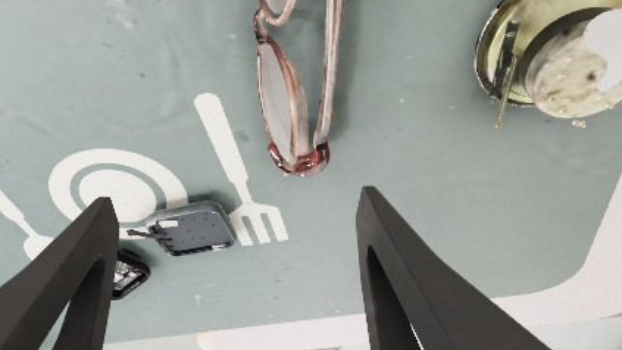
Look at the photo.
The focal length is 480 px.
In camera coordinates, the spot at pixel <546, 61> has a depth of 17 centimetres.
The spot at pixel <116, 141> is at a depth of 22 centimetres.
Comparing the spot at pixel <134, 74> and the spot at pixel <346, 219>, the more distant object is the spot at pixel <346, 219>.
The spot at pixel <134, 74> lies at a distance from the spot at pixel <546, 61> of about 16 centimetres.
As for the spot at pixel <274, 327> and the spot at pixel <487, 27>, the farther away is the spot at pixel <274, 327>.
